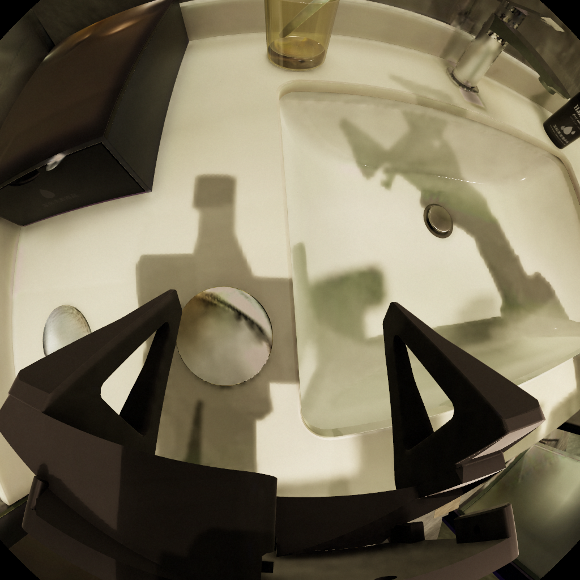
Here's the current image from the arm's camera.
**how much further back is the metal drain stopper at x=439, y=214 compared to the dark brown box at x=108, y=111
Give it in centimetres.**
26.5

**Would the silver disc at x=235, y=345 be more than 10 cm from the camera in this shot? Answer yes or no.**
Yes.

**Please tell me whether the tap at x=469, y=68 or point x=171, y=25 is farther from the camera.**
tap at x=469, y=68

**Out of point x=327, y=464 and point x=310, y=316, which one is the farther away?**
point x=310, y=316

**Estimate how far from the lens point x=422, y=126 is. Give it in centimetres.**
29.5

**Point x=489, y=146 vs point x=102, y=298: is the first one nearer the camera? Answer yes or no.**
No.

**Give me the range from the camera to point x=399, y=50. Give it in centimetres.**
23.5

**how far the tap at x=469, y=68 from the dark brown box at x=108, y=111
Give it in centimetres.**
40.3

